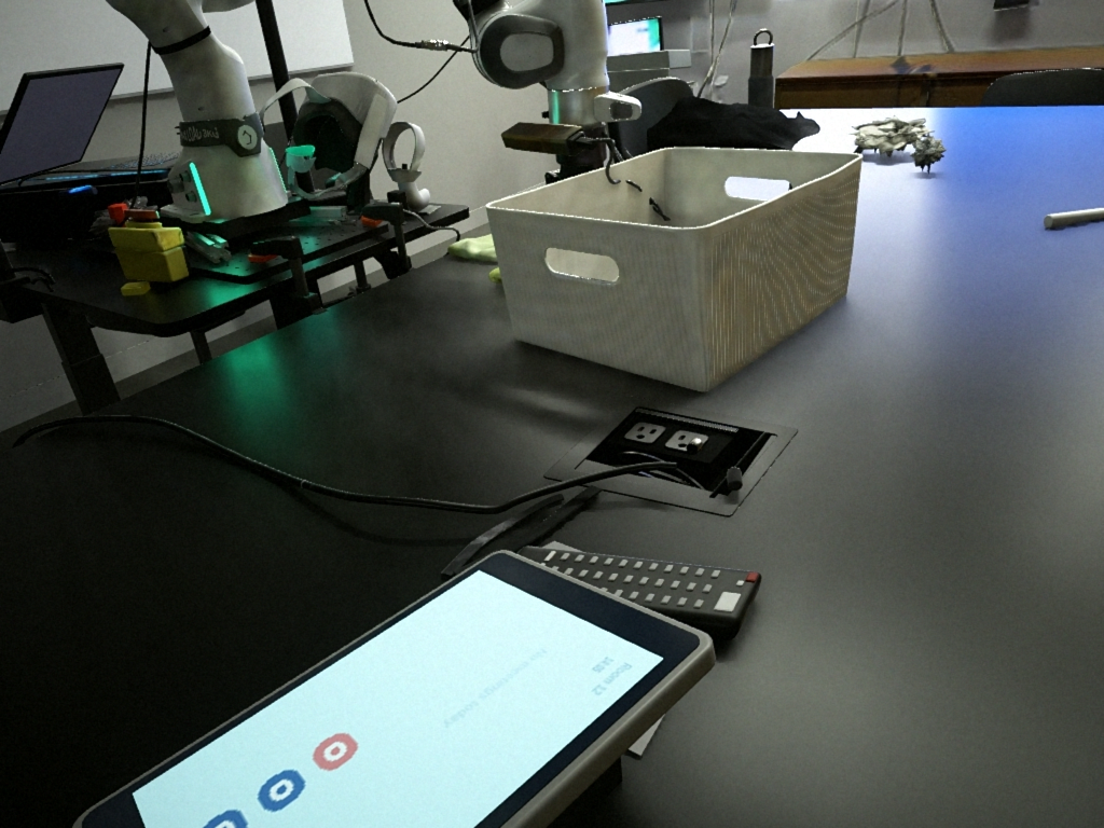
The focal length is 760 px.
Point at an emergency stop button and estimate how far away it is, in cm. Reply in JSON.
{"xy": [150, 246], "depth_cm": 105.5}
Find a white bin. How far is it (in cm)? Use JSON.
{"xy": [759, 256], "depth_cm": 77.6}
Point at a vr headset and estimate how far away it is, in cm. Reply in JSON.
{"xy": [361, 112], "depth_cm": 122.5}
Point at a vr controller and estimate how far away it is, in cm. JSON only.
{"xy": [405, 178], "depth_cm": 135.3}
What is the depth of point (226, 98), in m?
1.118
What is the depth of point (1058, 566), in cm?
50.8
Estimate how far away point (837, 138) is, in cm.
182.0
